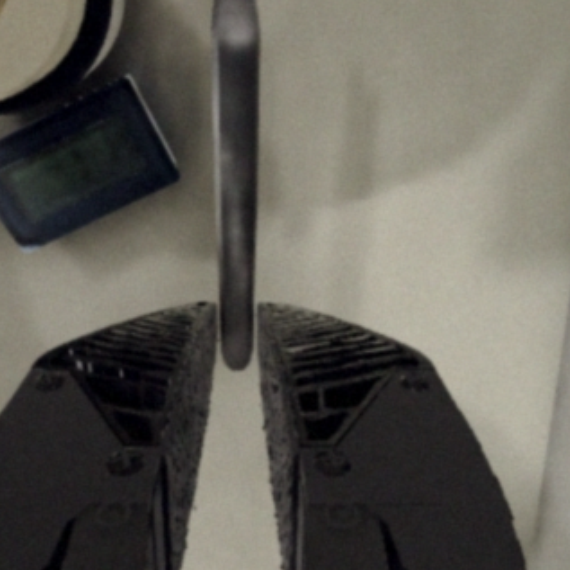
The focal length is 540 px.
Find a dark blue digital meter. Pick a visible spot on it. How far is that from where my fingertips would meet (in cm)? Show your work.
Where the fingertips would meet: pixel (237, 318), depth ~ 14.0 cm
Dark blue digital meter: pixel (58, 151), depth ~ 14.2 cm
Forward = object depth - fingertip depth = 14.2 - 14.0 = 0.2 cm
Right of the fingertips ~ -4.7 cm
Down from the fingertips ~ -4.3 cm
Total distance = sqrt(forward**2 + right**2 + down**2) = sqrt(0.2**2 + (-4.7)**2 + (-4.3)**2) = 6.4 cm
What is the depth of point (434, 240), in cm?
18.7
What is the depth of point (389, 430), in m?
0.07
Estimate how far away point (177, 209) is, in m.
0.17
